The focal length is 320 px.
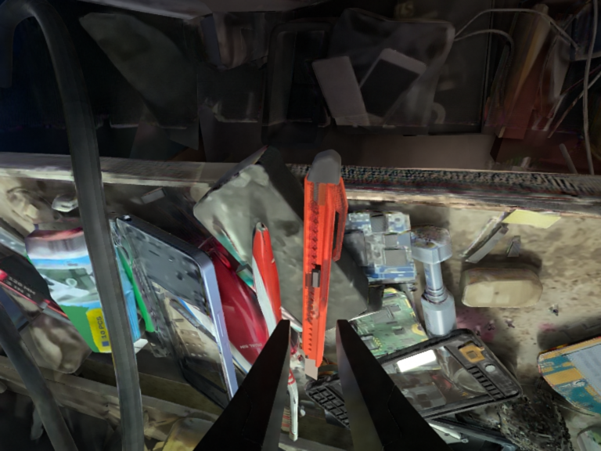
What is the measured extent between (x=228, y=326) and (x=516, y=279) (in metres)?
0.166

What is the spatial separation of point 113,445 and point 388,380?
0.330 metres

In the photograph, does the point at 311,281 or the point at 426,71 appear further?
the point at 426,71

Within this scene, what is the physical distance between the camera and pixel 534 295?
0.504 feet

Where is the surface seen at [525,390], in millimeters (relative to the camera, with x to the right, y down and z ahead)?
(143, 105, 201)

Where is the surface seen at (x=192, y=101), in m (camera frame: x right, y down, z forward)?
(-0.177, -0.203, 0.516)

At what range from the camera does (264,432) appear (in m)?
0.076

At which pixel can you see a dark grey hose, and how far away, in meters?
(52, 28), 0.180 meters

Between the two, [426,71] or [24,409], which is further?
[426,71]

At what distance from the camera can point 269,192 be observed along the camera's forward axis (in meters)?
0.134

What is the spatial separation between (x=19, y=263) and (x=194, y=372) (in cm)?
16.2

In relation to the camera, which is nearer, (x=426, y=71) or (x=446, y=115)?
(x=426, y=71)

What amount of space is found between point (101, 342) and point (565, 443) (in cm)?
30.1

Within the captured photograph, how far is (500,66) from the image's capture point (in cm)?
53.6

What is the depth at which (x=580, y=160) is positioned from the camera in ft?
1.811

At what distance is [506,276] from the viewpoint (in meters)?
0.153

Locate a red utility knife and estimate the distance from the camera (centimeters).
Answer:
(325, 199), 12.2 centimeters

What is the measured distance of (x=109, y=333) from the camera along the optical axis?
190 millimetres

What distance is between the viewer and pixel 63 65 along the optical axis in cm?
16.7
